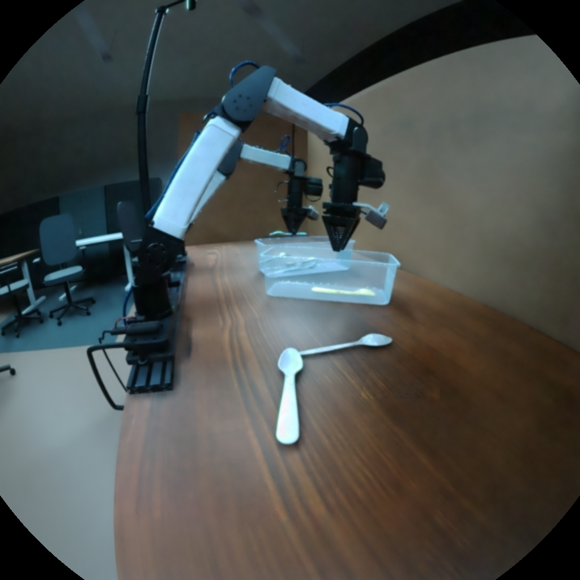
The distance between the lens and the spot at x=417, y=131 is 61 cm.
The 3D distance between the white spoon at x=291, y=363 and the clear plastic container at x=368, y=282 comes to 27 cm.
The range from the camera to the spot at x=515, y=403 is 21 cm.
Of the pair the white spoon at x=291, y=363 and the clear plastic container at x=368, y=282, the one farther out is the clear plastic container.
